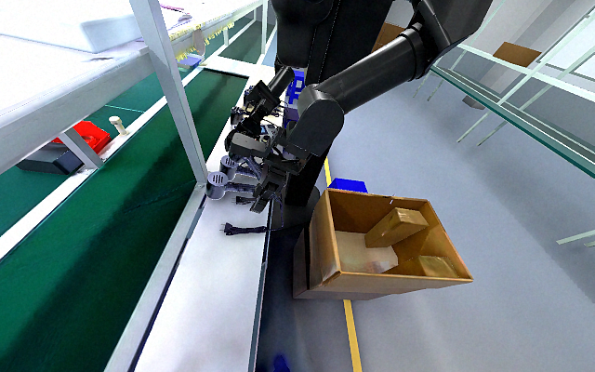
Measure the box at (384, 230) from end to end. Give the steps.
Physical size: about 34.2 cm
Endpoints: (365, 241), (420, 212)
Size in the image = sqrt((420 - 365)^2 + (241 - 212)^2) = 62 px
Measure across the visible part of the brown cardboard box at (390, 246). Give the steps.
Physical size: about 47.8 cm
Endpoints: (389, 293), (393, 194)
Size in the image = sqrt((393 - 389)^2 + (293 - 194)^2) = 99 px
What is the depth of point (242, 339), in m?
0.444
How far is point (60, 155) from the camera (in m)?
0.606
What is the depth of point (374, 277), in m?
0.579
